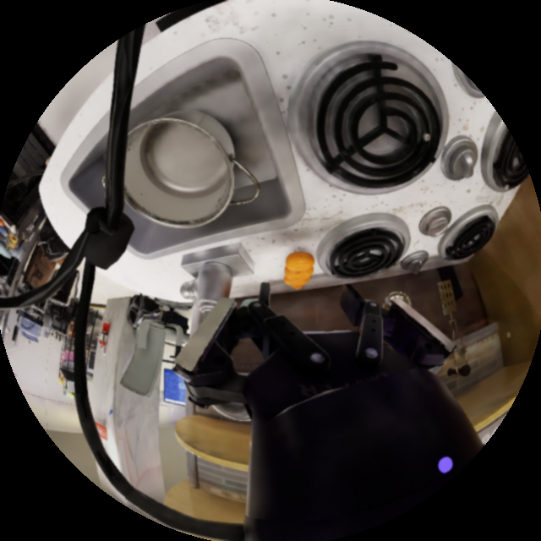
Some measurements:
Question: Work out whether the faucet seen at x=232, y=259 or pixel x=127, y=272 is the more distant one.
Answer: pixel x=127, y=272

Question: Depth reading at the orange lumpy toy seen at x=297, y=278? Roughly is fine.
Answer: approximately 26 centimeters

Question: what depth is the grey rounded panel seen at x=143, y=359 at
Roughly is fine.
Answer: approximately 120 centimeters

